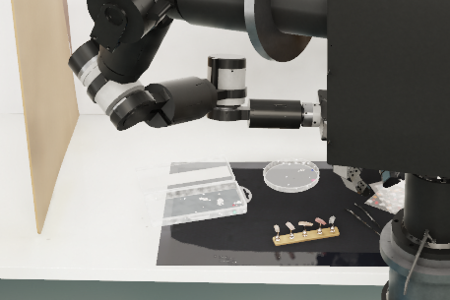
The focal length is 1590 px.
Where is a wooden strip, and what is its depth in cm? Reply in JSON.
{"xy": [278, 242], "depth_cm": 269.0}
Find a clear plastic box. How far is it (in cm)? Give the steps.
Position in the image: (180, 197)
Endpoints: (143, 197), (237, 183)
Span in the image = √((237 − 143)² + (197 − 183)²) = 95 px
True span ≈ 16.9 cm
Distance = focal length × true span / span in the image = 1590 × 16.9 / 95 = 282.9 cm
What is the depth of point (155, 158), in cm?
292.2
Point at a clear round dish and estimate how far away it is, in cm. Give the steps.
Position in the image: (281, 169)
Endpoints: (263, 178), (318, 171)
Span in the image = √((318 − 263)² + (178 − 171)²) = 55 px
True span ≈ 10.3 cm
Distance = focal length × true span / span in the image = 1590 × 10.3 / 55 = 297.8 cm
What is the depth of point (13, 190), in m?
2.834
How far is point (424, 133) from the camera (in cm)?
202.2
